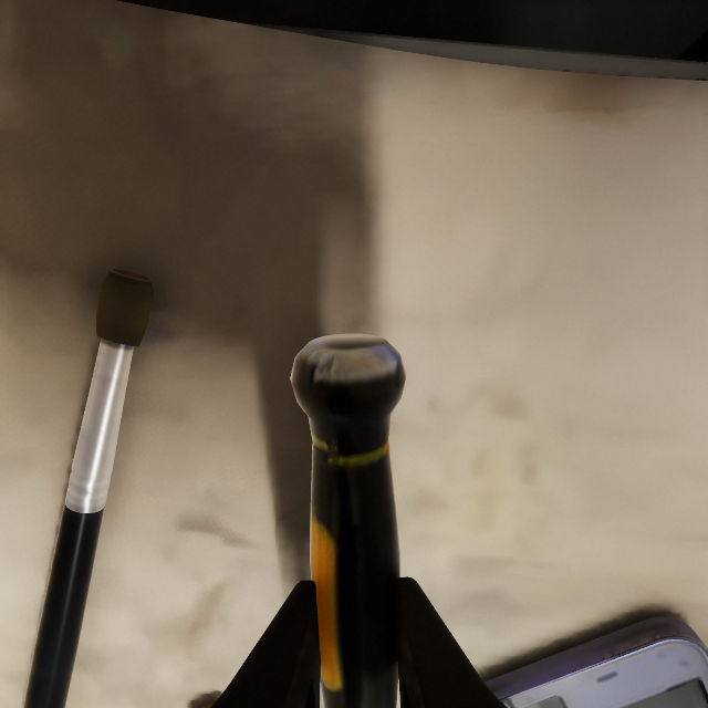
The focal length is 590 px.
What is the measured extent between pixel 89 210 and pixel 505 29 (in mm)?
553

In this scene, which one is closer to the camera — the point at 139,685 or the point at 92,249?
the point at 92,249

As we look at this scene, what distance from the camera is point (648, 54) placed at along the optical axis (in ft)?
1.89

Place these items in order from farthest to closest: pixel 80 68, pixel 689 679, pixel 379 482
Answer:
pixel 689 679
pixel 80 68
pixel 379 482

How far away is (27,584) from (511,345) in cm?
14.8

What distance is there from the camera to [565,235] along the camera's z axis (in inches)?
5.58

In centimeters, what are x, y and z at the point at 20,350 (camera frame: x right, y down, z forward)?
(-8.5, -0.1, 15.1)

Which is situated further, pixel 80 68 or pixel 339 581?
pixel 80 68

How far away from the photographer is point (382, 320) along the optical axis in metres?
0.15

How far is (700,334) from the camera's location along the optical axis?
0.15 meters

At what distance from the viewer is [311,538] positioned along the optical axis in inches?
3.82

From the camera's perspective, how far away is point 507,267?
14.4 centimetres

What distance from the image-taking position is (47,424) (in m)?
0.15

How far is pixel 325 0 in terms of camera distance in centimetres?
57.0

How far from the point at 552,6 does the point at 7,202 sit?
1.919 ft

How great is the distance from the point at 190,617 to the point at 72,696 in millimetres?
46

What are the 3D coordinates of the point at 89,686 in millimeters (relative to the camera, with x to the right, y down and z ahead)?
(-78, 97, 174)
